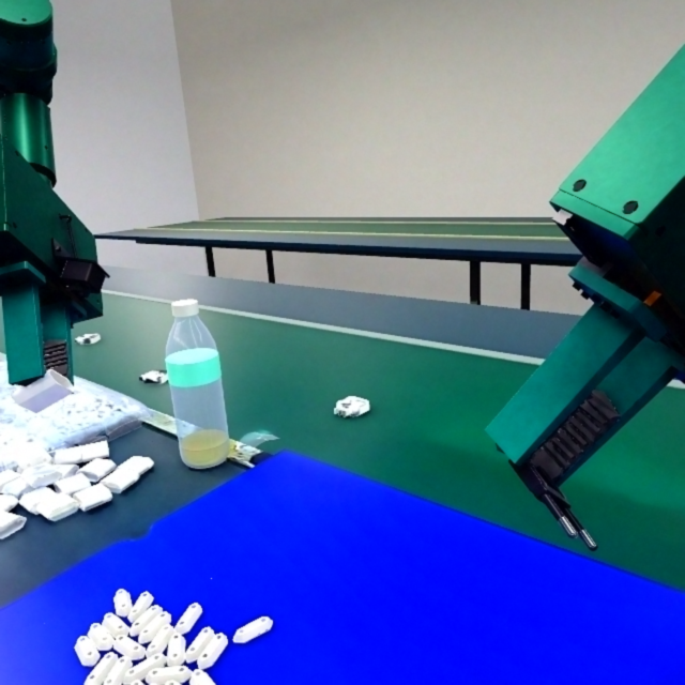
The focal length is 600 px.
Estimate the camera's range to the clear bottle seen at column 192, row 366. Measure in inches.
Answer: 27.3 inches
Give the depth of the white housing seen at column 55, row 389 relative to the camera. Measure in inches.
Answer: 17.5 inches
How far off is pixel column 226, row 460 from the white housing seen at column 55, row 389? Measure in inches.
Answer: 13.1 inches
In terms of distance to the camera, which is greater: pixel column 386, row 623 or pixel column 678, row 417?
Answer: pixel column 678, row 417
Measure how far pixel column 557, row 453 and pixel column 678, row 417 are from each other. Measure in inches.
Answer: 23.8 inches
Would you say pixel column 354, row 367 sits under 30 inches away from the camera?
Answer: no
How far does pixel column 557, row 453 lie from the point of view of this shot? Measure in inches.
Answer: 11.1 inches
